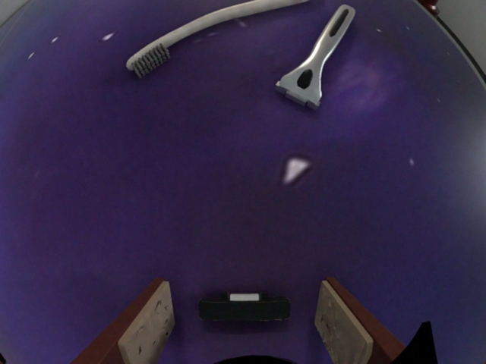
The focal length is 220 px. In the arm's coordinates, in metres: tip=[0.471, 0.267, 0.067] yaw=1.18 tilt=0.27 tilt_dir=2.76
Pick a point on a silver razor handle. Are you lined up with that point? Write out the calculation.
Silver razor handle: at (304, 92)
Going straight down, the gripper lands at: (245, 304)
Error right in the image ≈ 0.031 m
Error up in the image ≈ 0.103 m
Image right, in the arm's axes = (cos(yaw), sin(yaw)) = (cos(1.18), sin(1.18)) = (0.381, 0.925)
Image up, in the arm's axes = (-sin(yaw), cos(yaw)) = (-0.925, 0.381)
Move = error right · image right + error up · image up = 0.031 · (0.381, 0.925) + 0.103 · (-0.925, 0.381) = (-0.083, 0.068) m
New position = tip + move = (0.471, 0.267) + (-0.083, 0.068) = (0.388, 0.335) m
Distance to move = √((-0.083)² + 0.068²) = 0.107 m
Lined up (within 0.02 m)? 0.107 ≥ 0.02, so no
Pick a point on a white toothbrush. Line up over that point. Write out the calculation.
White toothbrush: at (149, 54)
Going straight down, the gripper lands at: (245, 304)
Error right in the image ≈ -0.063 m
Error up in the image ≈ 0.138 m
Image right, in the arm's axes = (cos(yaw), sin(yaw)) = (cos(1.18), sin(1.18)) = (0.381, 0.925)
Image up, in the arm's axes = (-sin(yaw), cos(yaw)) = (-0.925, 0.381)
Move = error right · image right + error up · image up = -0.063 · (0.381, 0.925) + 0.138 · (-0.925, 0.381) = (-0.152, -0.006) m
New position = tip + move = (0.471, 0.267) + (-0.152, -0.006) = (0.319, 0.261) m
Distance to move = √((-0.152)² + (-0.006)²) = 0.152 m
Lined up already (within 0.02 m)? 0.152 ≥ 0.02, so no
